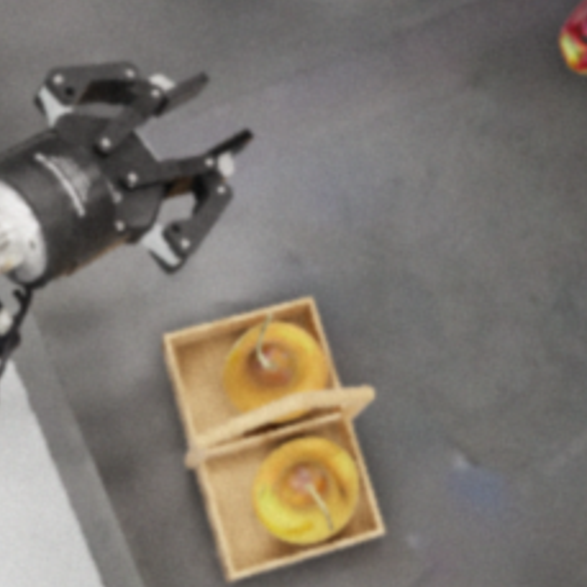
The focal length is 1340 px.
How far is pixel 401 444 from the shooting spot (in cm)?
102.9

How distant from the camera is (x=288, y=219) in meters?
1.064

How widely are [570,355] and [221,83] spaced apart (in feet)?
1.164

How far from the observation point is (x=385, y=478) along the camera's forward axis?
102.1 centimetres

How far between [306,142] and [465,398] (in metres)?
0.241

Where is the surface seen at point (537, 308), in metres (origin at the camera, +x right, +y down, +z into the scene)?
(0.195, 0.012, 1.073)

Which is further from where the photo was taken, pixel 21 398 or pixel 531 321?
pixel 21 398

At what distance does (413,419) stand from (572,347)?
0.473 ft

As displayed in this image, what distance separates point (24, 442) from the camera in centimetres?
178.0

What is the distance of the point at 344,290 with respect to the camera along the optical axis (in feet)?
3.461

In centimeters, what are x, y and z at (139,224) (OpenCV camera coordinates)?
(-8.7, -3.9, 76.3)

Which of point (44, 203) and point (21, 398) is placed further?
point (21, 398)

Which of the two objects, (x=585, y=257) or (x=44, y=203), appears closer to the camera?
(x=44, y=203)

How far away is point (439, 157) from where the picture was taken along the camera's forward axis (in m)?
1.096

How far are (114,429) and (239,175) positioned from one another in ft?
0.736

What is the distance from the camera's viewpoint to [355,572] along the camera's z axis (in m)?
1.000

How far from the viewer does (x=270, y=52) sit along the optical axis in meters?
1.100

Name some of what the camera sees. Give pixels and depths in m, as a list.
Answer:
- yellow pear [296,496]: 0.918 m
